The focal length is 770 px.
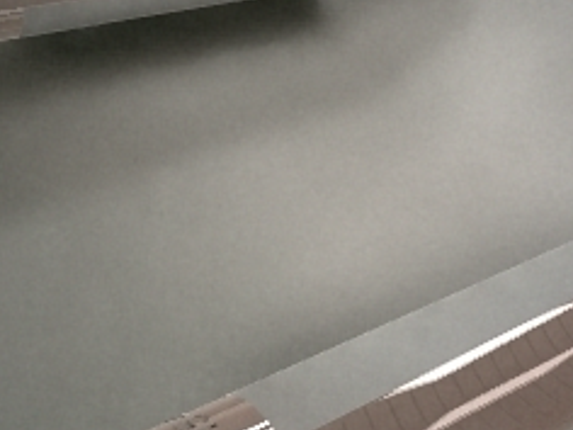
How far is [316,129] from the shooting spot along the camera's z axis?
108 mm

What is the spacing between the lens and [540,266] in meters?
0.08

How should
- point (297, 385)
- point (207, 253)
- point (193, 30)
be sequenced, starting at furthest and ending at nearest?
1. point (193, 30)
2. point (207, 253)
3. point (297, 385)

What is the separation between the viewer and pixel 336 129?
0.11 m

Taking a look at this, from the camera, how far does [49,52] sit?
105mm

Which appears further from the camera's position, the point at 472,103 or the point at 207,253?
the point at 472,103

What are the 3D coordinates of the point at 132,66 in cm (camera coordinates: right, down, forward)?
(-2.2, -2.1, 10.7)

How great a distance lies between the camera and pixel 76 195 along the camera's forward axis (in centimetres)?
9.2

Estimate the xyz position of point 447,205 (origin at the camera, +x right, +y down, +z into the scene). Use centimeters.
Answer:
(2.2, -0.1, 10.5)

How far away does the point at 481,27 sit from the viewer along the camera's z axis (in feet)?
0.43

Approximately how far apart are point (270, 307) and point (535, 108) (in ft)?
0.20

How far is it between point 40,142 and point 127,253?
2.0 centimetres

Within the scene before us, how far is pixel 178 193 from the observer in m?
0.10

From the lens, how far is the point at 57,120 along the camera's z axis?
0.322ft

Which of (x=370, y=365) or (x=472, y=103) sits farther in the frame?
(x=472, y=103)

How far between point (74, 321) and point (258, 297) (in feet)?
0.07

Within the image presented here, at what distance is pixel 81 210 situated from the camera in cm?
9.1

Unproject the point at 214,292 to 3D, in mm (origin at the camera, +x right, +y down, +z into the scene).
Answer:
(-8, 9, 88)

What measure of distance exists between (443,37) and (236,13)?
3.5cm

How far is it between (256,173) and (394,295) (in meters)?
0.02

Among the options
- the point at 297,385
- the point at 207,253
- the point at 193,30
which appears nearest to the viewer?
the point at 297,385

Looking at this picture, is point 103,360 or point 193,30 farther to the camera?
point 193,30
